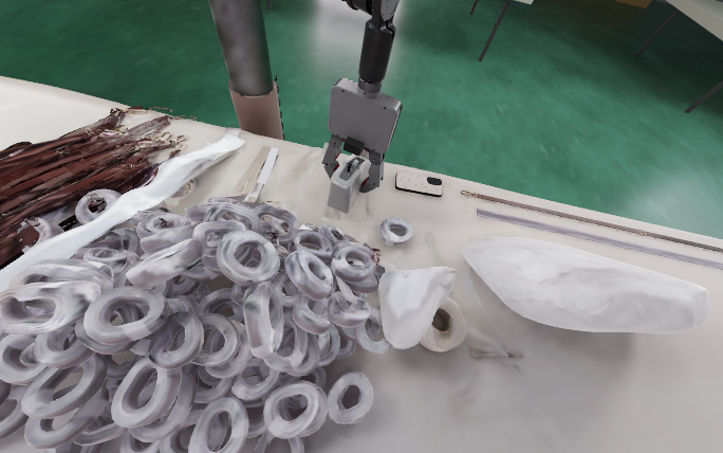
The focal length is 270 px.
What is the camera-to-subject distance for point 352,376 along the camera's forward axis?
0.508 meters

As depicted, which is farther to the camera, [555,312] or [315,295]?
[555,312]

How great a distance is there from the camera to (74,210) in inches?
24.01

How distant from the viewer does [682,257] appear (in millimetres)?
870

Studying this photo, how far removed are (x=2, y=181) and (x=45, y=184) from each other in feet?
0.372

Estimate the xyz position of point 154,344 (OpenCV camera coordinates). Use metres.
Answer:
(-0.294, 0.168, 0.387)

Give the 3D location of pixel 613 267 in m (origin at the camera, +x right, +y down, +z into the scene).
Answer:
(0.552, 0.089, 0.574)

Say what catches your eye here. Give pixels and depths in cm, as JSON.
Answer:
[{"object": "long thin strip", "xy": [590, 235], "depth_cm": 86.7}, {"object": "packed strap coil", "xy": [15, 311], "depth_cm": 37.5}, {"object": "long white plastic strip", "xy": [184, 168], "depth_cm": 71.3}, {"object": "large white bag", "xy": [551, 277], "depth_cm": 56.6}]

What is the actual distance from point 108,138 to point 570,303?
1.193m

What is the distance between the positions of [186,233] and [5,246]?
427 millimetres

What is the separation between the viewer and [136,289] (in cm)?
39.8

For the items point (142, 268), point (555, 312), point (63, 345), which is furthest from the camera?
point (555, 312)

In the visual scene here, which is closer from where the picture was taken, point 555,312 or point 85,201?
point 555,312

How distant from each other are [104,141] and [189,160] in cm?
23.5

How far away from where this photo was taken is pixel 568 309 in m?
0.495

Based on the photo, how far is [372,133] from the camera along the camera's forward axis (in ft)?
1.889

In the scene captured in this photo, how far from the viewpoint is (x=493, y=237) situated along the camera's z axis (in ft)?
2.574

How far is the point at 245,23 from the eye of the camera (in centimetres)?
73.7
